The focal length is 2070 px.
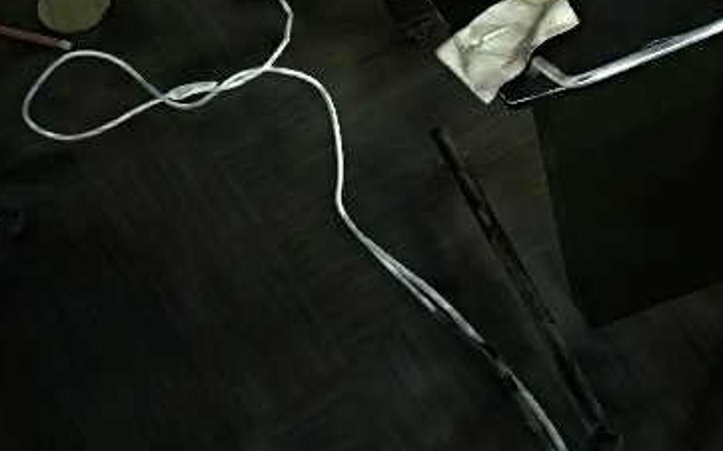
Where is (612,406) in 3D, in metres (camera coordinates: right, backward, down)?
(0.356, -2.942, 0.258)

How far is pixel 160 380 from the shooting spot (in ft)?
10.20

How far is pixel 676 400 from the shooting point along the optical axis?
2.93 metres

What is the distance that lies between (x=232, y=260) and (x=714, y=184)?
2.703 feet

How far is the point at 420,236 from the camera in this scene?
124.39 inches

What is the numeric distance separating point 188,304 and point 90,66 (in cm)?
51.6

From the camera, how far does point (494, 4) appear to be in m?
2.47

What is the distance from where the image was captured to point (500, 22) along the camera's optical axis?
2455 mm

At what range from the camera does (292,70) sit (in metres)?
3.37

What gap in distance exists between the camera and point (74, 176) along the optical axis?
334.6 cm

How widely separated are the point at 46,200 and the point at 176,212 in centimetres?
21.9

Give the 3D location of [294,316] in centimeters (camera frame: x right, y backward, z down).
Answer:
(-10.0, -312.5, 13.6)

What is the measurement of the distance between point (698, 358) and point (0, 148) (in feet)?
3.93

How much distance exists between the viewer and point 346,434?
118.14 inches

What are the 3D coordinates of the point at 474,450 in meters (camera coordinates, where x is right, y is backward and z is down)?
(0.160, -2.947, 0.318)

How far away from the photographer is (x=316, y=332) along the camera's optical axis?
10.180 ft
